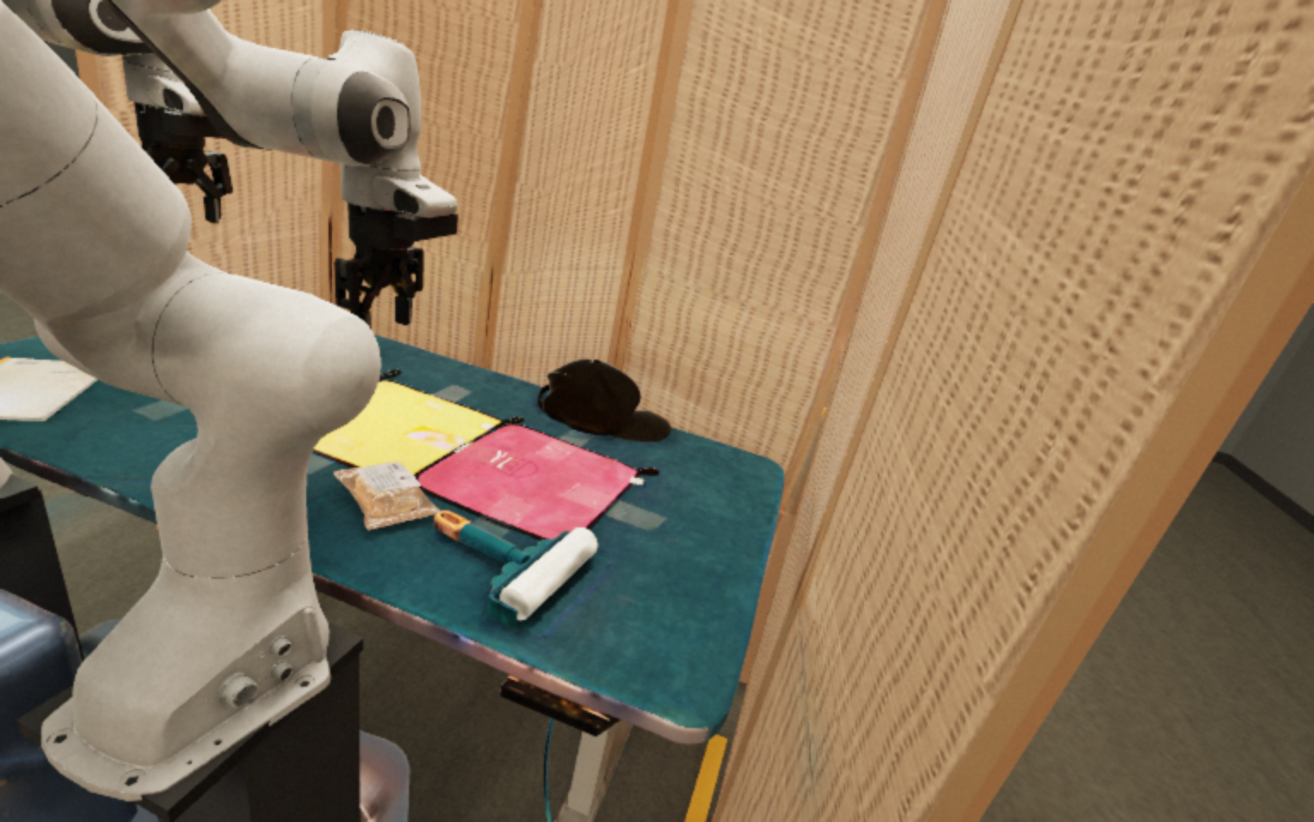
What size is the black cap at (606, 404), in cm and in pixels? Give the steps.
True size ≈ 27.6 cm
Edge pixels: (547, 375), (667, 434)
Apparent size = √((667 − 547)² + (434 − 375)²) = 134 px
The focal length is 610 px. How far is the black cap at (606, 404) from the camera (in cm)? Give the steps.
Distance from the camera = focal length × true size ÷ apparent size = 610 × 27.6 ÷ 134 = 125.6 cm
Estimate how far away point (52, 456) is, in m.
0.84
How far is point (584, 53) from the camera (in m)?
1.35
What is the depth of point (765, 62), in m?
1.17
